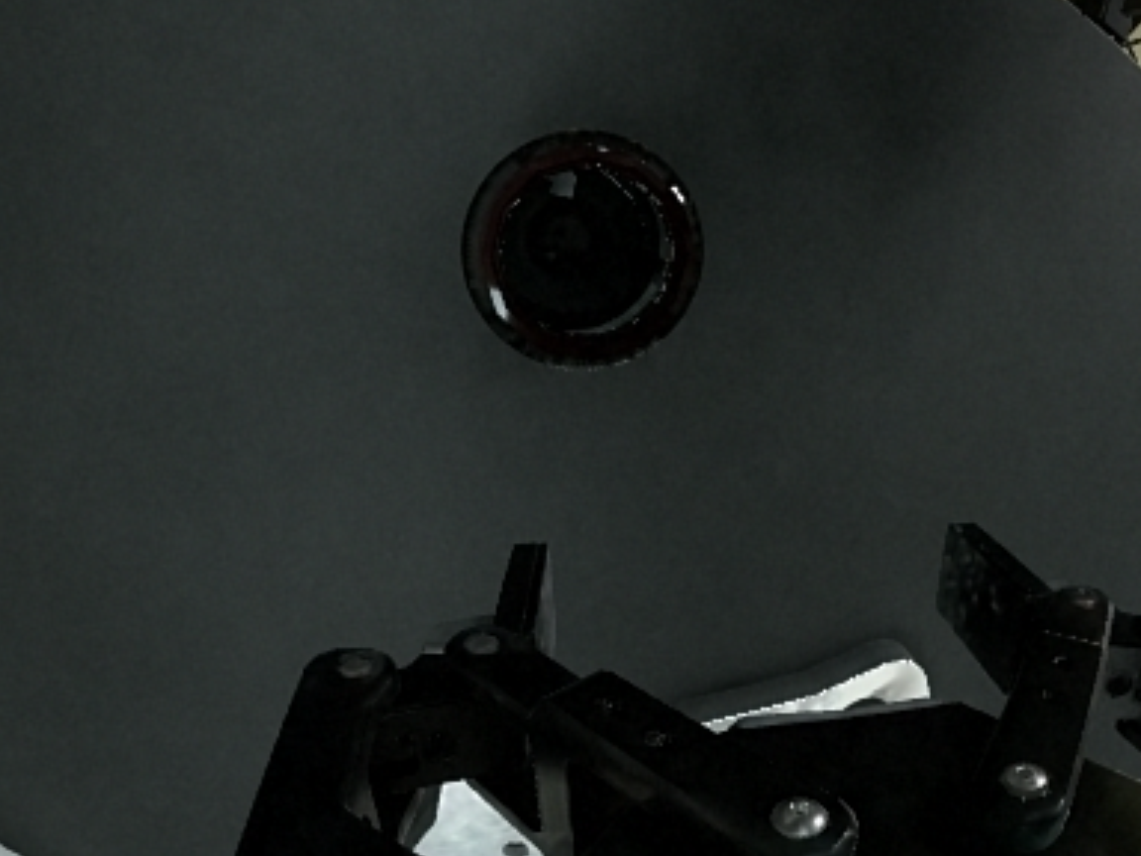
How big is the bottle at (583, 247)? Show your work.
Real size ≈ 6.2 cm
Edges: (496, 335), (668, 163)
Apparent size = √((668 − 496)² + (335 − 163)²) = 243 px
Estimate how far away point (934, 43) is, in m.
0.255
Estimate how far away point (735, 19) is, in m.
0.251
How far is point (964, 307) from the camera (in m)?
0.289
